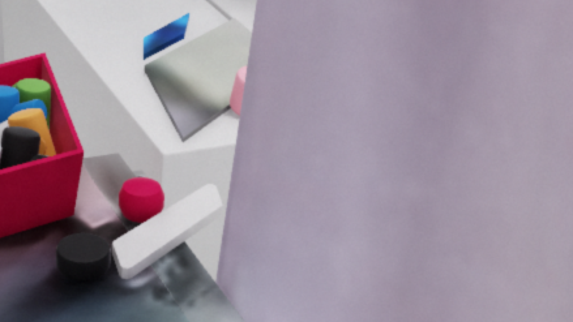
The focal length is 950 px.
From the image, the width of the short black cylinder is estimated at 5 cm.
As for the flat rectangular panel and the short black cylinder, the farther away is the flat rectangular panel.
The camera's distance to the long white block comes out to 84 cm.
